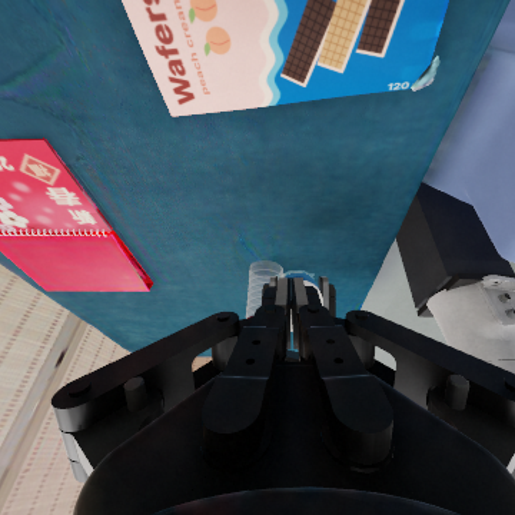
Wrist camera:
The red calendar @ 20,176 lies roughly 16 in from the fingertips.
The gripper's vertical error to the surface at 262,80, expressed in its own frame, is 5 in up.
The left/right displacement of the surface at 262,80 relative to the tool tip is 1 in to the left.
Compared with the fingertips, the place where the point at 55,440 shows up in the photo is lower.
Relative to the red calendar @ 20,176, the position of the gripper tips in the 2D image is lower.
